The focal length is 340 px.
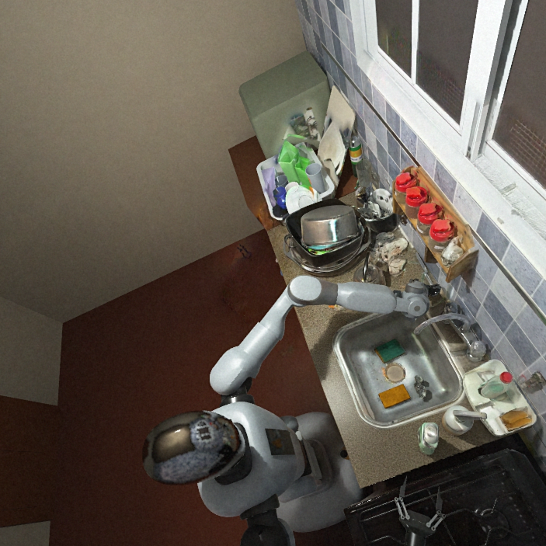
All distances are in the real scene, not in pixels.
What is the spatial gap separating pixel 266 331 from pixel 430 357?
0.76m

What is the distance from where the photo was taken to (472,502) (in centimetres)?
94.9

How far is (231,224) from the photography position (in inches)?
114.40

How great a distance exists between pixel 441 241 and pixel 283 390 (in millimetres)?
1601

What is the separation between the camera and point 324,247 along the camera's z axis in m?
1.42

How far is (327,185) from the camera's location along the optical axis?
5.520 feet

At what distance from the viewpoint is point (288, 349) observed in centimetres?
236.8

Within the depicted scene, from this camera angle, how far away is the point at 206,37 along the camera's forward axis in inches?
74.00

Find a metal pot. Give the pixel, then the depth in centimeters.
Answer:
(333, 231), 139.4 centimeters

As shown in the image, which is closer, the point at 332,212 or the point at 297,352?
the point at 332,212

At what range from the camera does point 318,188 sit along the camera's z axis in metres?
1.68

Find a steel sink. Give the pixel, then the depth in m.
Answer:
(449, 373), 1.199 m

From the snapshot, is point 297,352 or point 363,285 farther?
point 297,352

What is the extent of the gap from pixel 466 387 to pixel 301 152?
141.8cm

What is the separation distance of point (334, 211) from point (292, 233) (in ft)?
0.76

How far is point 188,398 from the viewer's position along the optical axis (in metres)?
2.44

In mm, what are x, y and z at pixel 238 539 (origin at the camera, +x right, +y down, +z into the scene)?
(-197, 1581, 1854)

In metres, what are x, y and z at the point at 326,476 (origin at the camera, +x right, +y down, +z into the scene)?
(0.273, 1.026, 1.577)

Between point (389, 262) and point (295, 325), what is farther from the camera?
point (295, 325)
